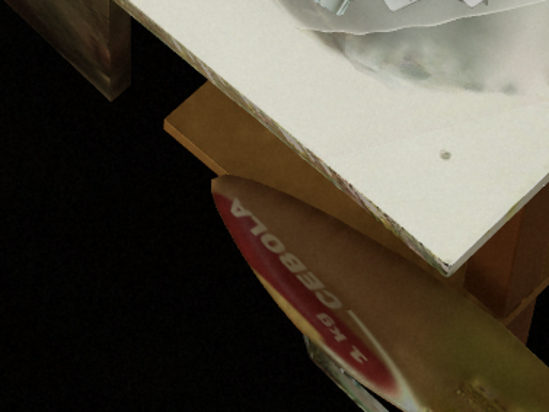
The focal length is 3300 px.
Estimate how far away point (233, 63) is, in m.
2.009
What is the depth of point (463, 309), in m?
2.254
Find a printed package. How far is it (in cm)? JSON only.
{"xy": [310, 268], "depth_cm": 224.5}
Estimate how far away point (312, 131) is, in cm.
198.6
